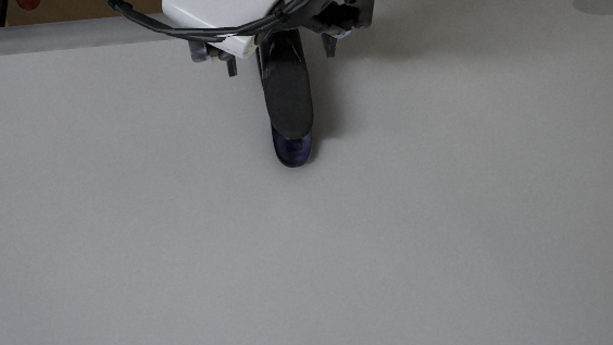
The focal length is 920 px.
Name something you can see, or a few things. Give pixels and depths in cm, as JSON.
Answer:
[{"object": "black stapler", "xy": [297, 131], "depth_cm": 76.3}]

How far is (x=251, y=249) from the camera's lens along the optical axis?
0.792 metres

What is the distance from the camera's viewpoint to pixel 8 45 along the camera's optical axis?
858 millimetres

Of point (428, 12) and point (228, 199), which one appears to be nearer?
point (228, 199)

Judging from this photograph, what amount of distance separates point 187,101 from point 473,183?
0.267m

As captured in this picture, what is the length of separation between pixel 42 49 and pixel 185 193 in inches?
7.78

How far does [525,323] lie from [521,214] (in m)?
0.094

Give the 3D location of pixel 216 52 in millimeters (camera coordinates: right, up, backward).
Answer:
(-70, 93, -716)

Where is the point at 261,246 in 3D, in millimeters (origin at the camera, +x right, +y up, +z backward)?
(-39, -64, -792)

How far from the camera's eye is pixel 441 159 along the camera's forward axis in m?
0.818

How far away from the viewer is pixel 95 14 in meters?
1.679

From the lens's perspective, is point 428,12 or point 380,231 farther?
point 428,12

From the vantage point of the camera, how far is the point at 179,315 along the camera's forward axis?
2.537 ft

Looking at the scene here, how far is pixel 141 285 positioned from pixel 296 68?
0.227m

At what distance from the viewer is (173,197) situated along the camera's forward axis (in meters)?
0.807

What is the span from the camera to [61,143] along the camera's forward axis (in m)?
0.825

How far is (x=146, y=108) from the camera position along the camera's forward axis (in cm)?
83.5
